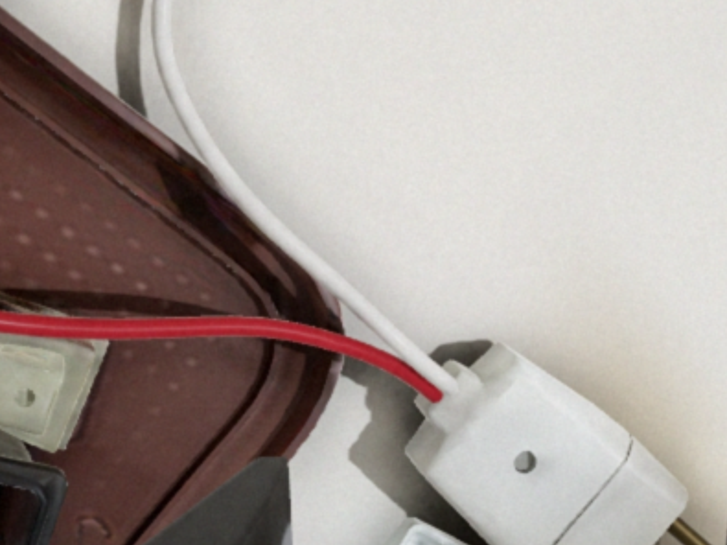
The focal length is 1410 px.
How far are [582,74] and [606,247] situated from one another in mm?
36

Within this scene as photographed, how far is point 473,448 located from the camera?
267 mm

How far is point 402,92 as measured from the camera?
26.6 centimetres

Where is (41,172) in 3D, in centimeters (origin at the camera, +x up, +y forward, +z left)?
(1.8, 25.0, 5.7)

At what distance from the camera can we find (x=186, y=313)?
10.33 inches

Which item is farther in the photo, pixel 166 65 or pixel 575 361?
pixel 575 361

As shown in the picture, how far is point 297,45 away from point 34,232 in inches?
2.30

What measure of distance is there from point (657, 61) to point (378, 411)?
8.9 cm

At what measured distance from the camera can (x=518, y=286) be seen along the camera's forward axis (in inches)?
11.07

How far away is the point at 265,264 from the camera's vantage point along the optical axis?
0.866 ft

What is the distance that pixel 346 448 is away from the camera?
0.918 ft

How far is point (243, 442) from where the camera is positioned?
0.269 m

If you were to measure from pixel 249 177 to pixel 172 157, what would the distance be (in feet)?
0.060

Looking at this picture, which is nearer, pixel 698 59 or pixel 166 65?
pixel 166 65

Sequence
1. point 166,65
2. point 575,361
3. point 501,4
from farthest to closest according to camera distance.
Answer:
point 575,361 → point 501,4 → point 166,65

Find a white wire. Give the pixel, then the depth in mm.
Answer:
[359,302], 251 mm

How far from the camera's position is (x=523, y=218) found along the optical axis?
27.8 cm

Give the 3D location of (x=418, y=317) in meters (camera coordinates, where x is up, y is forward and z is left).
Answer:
(-0.009, 0.277, -0.011)

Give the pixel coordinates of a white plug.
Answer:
(619, 503)
